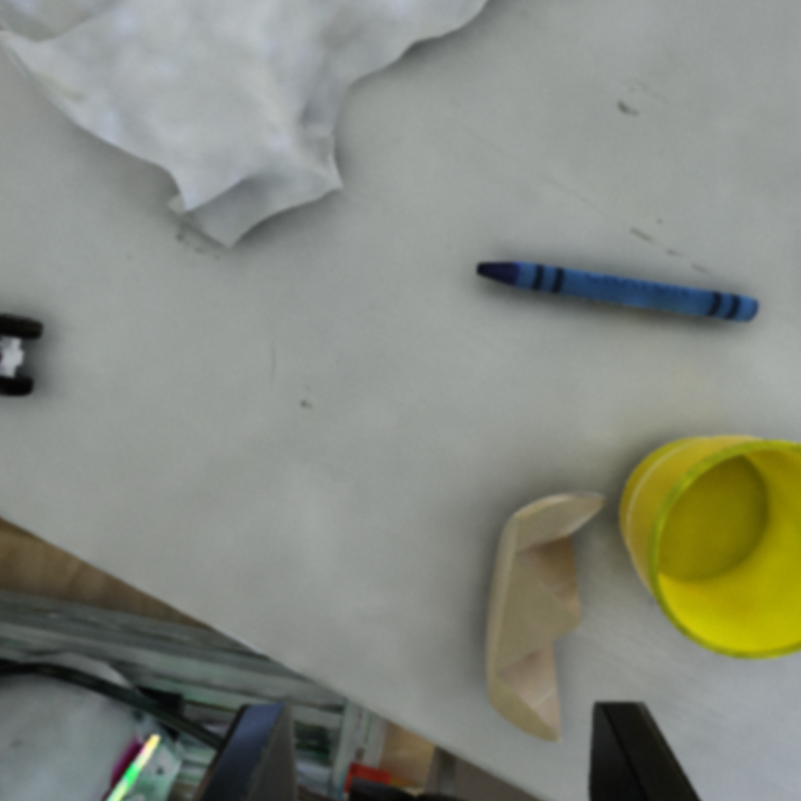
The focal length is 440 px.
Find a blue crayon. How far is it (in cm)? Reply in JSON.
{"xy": [574, 281], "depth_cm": 12.9}
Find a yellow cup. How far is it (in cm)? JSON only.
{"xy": [709, 550], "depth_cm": 14.3}
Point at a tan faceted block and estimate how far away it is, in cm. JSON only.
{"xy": [523, 638], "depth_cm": 12.4}
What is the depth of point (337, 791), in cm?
36.4
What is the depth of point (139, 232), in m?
0.136
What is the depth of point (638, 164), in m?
0.134
